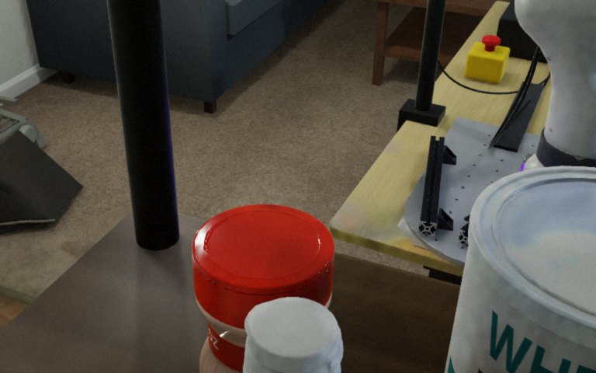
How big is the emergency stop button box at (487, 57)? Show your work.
True size ≈ 10.2 cm
Edge pixels: (483, 81), (492, 35)
Size in pixels = √((492 - 483)² + (81 - 35)²) = 47 px
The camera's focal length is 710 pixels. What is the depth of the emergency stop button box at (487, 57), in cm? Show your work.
Distance = focal length × true size / size in pixels = 710 × 10.2 / 47 = 154.1 cm
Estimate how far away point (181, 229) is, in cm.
48.8
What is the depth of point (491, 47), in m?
1.552
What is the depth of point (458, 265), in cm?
103.7
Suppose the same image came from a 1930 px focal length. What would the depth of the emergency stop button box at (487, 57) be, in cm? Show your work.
Distance = focal length × true size / size in pixels = 1930 × 10.2 / 47 = 418.9 cm
